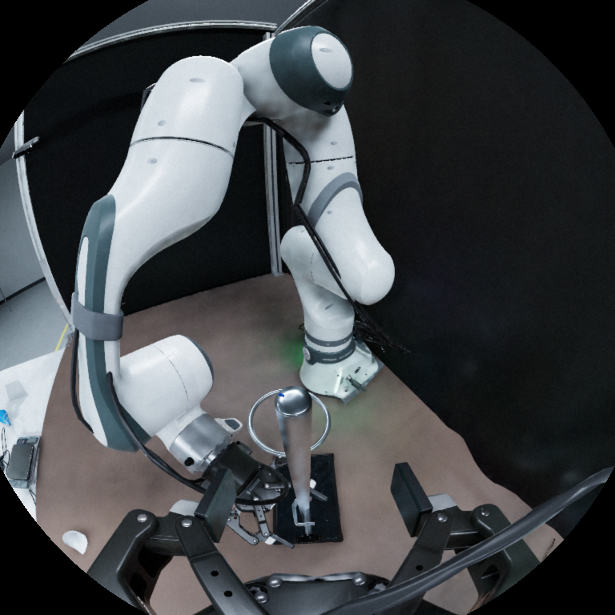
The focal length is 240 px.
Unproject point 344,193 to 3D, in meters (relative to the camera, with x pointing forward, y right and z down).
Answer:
(0.318, 0.054, -0.167)

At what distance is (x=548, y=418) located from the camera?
23.9 cm

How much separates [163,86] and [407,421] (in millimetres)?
736

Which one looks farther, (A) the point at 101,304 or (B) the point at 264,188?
(B) the point at 264,188

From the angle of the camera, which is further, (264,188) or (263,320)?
(264,188)

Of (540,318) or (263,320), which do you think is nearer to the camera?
(540,318)

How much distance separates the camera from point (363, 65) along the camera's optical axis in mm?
377

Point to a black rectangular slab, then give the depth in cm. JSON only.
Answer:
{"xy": [294, 526], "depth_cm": 31.5}

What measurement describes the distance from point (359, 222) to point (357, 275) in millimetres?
85

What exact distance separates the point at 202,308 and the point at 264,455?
0.669m

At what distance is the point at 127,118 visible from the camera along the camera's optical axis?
51.0 cm

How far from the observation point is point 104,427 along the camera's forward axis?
142mm

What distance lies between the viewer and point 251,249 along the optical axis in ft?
3.605

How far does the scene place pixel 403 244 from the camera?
0.513 metres

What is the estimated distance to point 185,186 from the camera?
0.155 metres

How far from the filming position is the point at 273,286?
1079 mm

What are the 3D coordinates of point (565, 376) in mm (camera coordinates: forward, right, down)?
(216, 433, 116)

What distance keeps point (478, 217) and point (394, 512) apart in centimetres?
59.4
